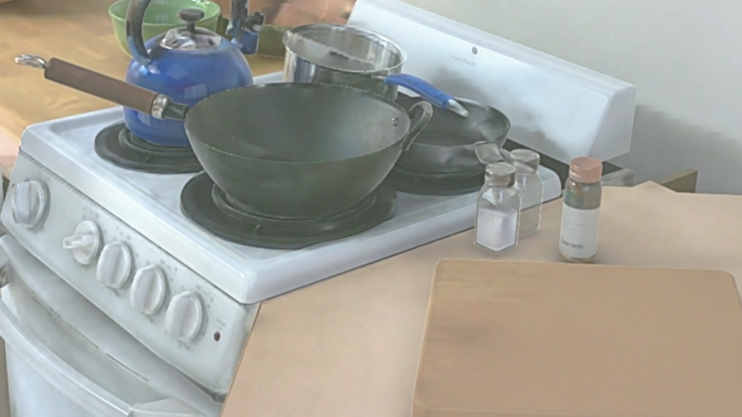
From end to end, how long is the salt shaker at [496, 191]? Give it in feet. Digits only.
Answer: 0.3
Is the salt shaker at [496, 191]'s width bigger than 0.25ft?
Answer: No
Tell me the distance from the viewpoint to the spice jar at [581, 202]. Give it in feet. Digits only.
Answer: 4.4
Tell me the distance from the viewpoint to the black wok. Give it in feet. Digits only.
Answer: 4.9
